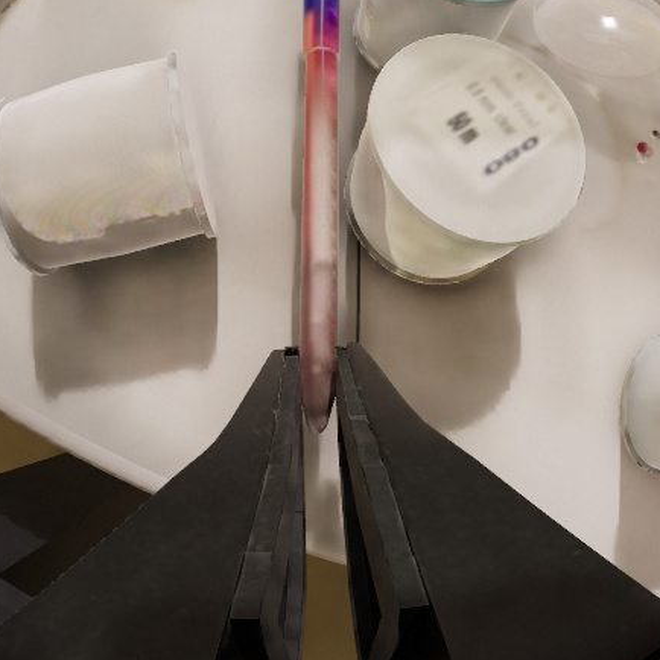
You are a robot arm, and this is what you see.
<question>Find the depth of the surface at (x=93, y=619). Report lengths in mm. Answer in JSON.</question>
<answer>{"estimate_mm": 34}</answer>
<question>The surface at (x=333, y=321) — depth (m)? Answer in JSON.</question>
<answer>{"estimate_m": 0.101}</answer>
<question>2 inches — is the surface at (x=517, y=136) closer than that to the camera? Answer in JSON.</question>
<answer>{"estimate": false}</answer>
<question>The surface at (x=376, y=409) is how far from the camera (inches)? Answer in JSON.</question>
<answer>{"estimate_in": 2.7}</answer>
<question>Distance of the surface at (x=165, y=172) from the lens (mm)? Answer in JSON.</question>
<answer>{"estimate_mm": 94}</answer>
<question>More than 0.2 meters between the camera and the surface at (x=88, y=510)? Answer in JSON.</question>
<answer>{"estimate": true}</answer>
